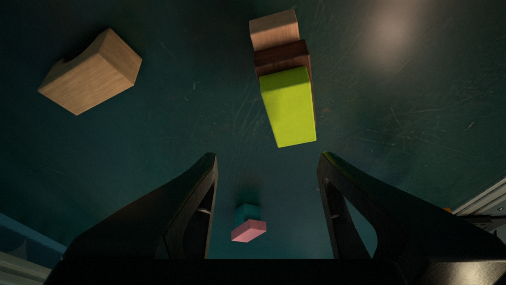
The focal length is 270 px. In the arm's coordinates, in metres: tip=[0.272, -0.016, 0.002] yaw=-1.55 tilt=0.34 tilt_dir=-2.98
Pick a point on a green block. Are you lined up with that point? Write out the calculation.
Green block: pixel (279, 103)
Where the gripper would land: (260, 71)
Gap right in the picture ≈ 0.006 m
Gap up in the picture ≈ 0.013 m (measured in the arm's xy plane; from this camera angle, the point appears below the landing spot)
Picture right, in the arm's axes = (cos(yaw), sin(yaw)) = (cos(-1.55), sin(-1.55)) = (0.021, -1.000)
Picture up, in the arm's axes = (-sin(yaw), cos(yaw)) = (1.000, 0.021)
Move = gap right × picture right + gap up × picture up = 0.006 × (0.021, -1.000) + 0.013 × (1.000, 0.021) = (0.013, -0.006) m
New position = tip + move = (0.272, -0.016) + (0.013, -0.006) = (0.285, -0.022) m
Length of the move = √(0.013² + (-0.006)²) = 0.014 m
Lined up (within 0.02 m)? 0.014 < 0.02, so yes
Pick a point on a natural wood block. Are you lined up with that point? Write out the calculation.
Natural wood block: pixel (259, 32)
Where the gripper would land: (260, 71)
Gap right in the picture ≈ -0.002 m
Gap up in the picture ≈ 0.035 m
Picture right, in the arm's axes = (cos(yaw), sin(yaw)) = (cos(-1.55), sin(-1.55)) = (0.021, -1.000)
Picture up, in the arm's axes = (-sin(yaw), cos(yaw)) = (1.000, 0.021)
Move = gap right × picture right + gap up × picture up = -0.002 × (0.021, -1.000) + 0.035 × (1.000, 0.021) = (0.035, 0.003) m
New position = tip + move = (0.272, -0.016) + (0.035, 0.003) = (0.307, -0.013) m
Length of the move = √(0.035² + 0.003²) = 0.035 m
Lined up (within 0.02 m)? 0.035 ≥ 0.02, so no
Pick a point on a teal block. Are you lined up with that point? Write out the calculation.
Teal block: pixel (246, 208)
Where the gripper would land: (260, 71)
Gap right in the picture ≈ -0.014 m
Gap up in the picture ≈ -0.270 m
Picture right, in the arm's axes = (cos(yaw), sin(yaw)) = (cos(-1.55), sin(-1.55)) = (0.021, -1.000)
Picture up, in the arm's axes = (-sin(yaw), cos(yaw)) = (1.000, 0.021)
Move = gap right × picture right + gap up × picture up = -0.014 × (0.021, -1.000) + (-0.270) × (1.000, 0.021) = (-0.270, 0.008) m
New position = tip + move = (0.272, -0.016) + (-0.270, 0.008) = (0.002, -0.008) m
Length of the move = √((-0.270)² + 0.008²) = 0.270 m
Lined up (within 0.02 m)? 0.270 ≥ 0.02, so no
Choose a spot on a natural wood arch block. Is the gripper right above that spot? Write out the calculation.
Natural wood arch block: pixel (105, 62)
Where the gripper would land: (260, 71)
Gap right in the picture ≈ -0.095 m
Gap up in the picture ≈ 0.010 m
Picture right, in the arm's axes = (cos(yaw), sin(yaw)) = (cos(-1.55), sin(-1.55)) = (0.021, -1.000)
Picture up, in the arm's axes = (-sin(yaw), cos(yaw)) = (1.000, 0.021)
Move = gap right × picture right + gap up × picture up = -0.095 × (0.021, -1.000) + 0.010 × (1.000, 0.021) = (0.008, 0.095) m
New position = tip + move = (0.272, -0.016) + (0.008, 0.095) = (0.280, 0.079) m
Length of the move = √(0.008² + 0.095²) = 0.095 m
Lined up (within 0.02 m)? 0.095 ≥ 0.02, so no
